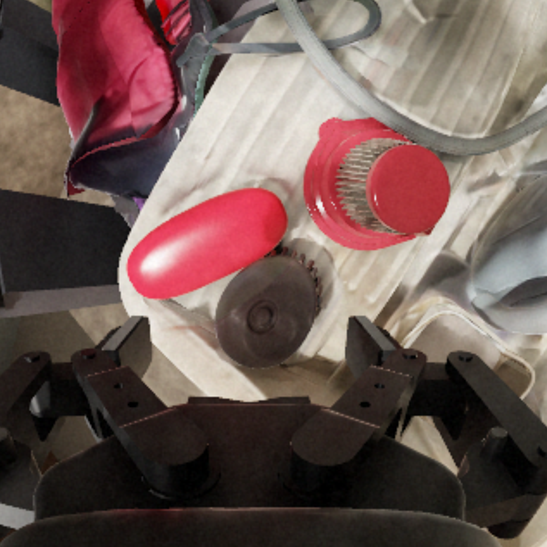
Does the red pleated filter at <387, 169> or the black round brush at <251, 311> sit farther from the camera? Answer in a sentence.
Of the red pleated filter at <387, 169> and the black round brush at <251, 311>, the one farther from the camera is the black round brush.
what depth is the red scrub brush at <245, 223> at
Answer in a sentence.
The red scrub brush at <245, 223> has a depth from the camera of 22.9 centimeters.
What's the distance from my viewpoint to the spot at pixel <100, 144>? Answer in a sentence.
The camera is separated from the spot at pixel <100, 144> by 27.5 centimeters.
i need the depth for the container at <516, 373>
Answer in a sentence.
The picture puts the container at <516, 373> at a depth of 33.7 centimeters.
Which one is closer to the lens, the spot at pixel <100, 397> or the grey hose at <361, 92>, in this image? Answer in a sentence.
Of the grey hose at <361, 92> and the spot at pixel <100, 397>, the one nearer the lens is the spot at pixel <100, 397>.
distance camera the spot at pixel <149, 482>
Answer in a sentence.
From the lens, the spot at pixel <149, 482> is about 5.0 centimeters away.
